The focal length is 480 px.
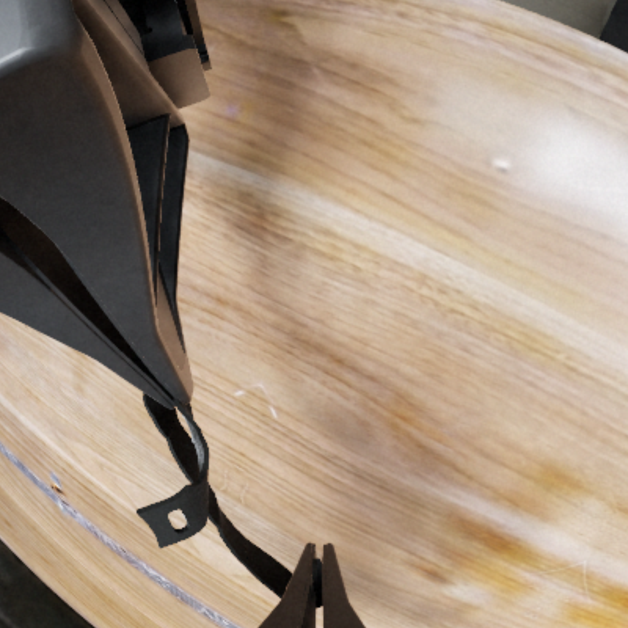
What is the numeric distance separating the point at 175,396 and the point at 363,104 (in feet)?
0.46

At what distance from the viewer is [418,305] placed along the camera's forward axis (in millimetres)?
205

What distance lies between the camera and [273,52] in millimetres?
199

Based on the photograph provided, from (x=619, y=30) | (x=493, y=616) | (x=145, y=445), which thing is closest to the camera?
(x=493, y=616)

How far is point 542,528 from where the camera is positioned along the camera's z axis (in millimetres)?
207

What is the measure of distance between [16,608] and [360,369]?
648 millimetres

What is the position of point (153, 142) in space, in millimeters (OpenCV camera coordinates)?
(-37, -40, 103)

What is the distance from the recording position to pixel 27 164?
0.05 metres

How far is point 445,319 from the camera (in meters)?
0.20

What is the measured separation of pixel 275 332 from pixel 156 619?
38.1 cm

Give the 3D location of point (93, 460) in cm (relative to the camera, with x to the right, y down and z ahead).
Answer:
(-18.3, 11.7, 35.7)

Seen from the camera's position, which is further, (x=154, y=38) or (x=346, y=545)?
(x=346, y=545)

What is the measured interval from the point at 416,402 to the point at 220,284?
115mm

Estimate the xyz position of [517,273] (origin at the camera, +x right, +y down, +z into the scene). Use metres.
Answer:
(0.082, -0.017, 0.183)

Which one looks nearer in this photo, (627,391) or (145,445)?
(627,391)

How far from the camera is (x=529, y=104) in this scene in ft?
0.53

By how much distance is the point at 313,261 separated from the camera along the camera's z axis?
0.725ft

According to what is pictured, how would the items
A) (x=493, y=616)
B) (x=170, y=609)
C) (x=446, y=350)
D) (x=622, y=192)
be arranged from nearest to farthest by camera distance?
(x=622, y=192), (x=446, y=350), (x=493, y=616), (x=170, y=609)

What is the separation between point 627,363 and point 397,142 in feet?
0.44

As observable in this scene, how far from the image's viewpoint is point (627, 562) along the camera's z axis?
0.625 feet

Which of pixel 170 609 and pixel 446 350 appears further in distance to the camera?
pixel 170 609

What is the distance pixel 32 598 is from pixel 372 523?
1.934 ft

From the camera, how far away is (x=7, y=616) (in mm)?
485
